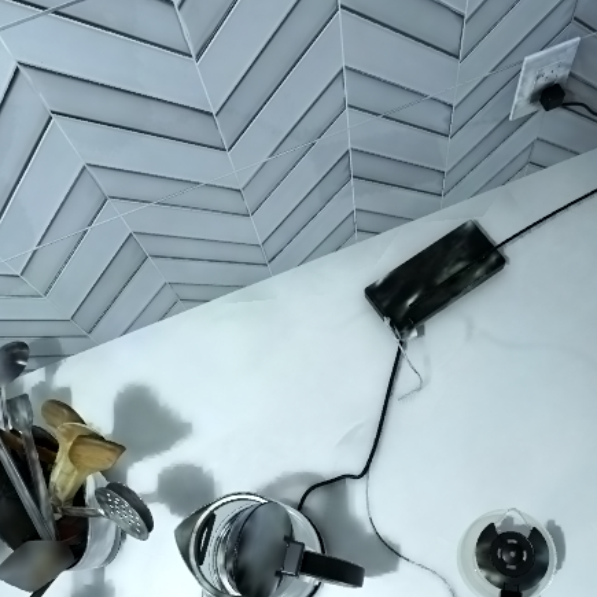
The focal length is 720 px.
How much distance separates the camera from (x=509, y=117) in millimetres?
1033

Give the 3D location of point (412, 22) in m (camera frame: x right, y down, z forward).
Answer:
(0.124, -0.293, 0.807)

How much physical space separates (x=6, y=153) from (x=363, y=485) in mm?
627

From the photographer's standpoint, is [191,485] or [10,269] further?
[191,485]

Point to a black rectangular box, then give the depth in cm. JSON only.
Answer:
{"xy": [430, 269], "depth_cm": 112.4}

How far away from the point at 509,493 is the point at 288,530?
15.08 inches

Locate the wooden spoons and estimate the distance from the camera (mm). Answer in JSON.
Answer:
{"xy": [91, 457], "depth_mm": 866}

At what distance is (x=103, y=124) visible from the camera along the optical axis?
2.530 ft

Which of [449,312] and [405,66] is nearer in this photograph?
[405,66]

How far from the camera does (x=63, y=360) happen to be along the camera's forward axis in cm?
116.5

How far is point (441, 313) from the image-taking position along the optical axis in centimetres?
112.3

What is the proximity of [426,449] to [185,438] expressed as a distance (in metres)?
0.36

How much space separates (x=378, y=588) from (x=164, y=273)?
53.9 centimetres

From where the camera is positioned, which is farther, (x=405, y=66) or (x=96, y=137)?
(x=405, y=66)

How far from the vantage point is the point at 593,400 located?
1039 mm

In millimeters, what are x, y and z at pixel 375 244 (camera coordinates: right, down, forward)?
(126, -85, 1185)

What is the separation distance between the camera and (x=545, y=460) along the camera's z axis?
1011 mm

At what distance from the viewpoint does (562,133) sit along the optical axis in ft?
3.70

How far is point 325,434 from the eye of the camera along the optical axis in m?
1.07
